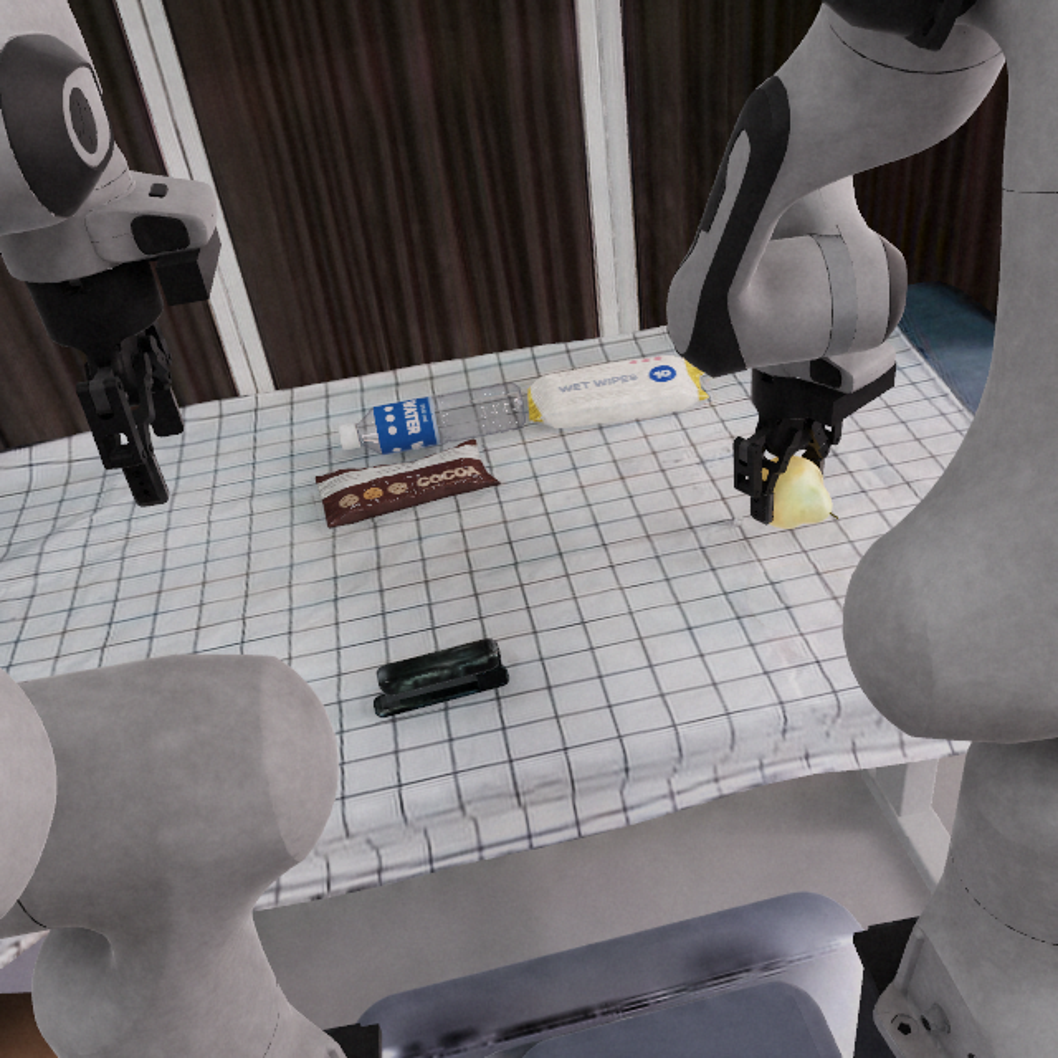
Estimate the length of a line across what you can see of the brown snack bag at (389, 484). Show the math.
Real size ~ 19.3 cm
Opposite edges: (322, 502), (482, 461)
Size in pixels = sqrt((482 - 322)**2 + (502 - 461)**2) = 165 px
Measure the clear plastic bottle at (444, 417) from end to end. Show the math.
Real size ~ 20.5 cm
Opposite edges: (357, 434), (523, 403)
Size in pixels = sqrt((523 - 357)**2 + (434 - 403)**2) = 169 px
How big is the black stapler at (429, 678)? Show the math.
Real size ~ 10.7 cm
Opposite edges: (383, 691), (500, 660)
Size in pixels = sqrt((500 - 383)**2 + (691 - 660)**2) = 121 px
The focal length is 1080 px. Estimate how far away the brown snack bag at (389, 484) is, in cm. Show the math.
Depth = focal length * real size / size in pixels = 1080 * 19.3 / 165 = 126.3 cm
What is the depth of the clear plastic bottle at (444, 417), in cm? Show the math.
Depth = focal length * real size / size in pixels = 1080 * 20.5 / 169 = 131.0 cm
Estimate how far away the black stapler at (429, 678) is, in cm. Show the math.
Depth = focal length * real size / size in pixels = 1080 * 10.7 / 121 = 95.5 cm
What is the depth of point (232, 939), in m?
0.512
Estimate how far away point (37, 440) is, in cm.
141.6
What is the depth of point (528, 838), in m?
0.907
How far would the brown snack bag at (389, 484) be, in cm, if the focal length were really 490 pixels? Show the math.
Depth = focal length * real size / size in pixels = 490 * 19.3 / 165 = 57.3 cm
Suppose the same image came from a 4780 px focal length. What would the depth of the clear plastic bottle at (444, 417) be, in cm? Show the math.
Depth = focal length * real size / size in pixels = 4780 * 20.5 / 169 = 579.8 cm
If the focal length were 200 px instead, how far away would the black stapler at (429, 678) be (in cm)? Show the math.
Depth = focal length * real size / size in pixels = 200 * 10.7 / 121 = 17.7 cm
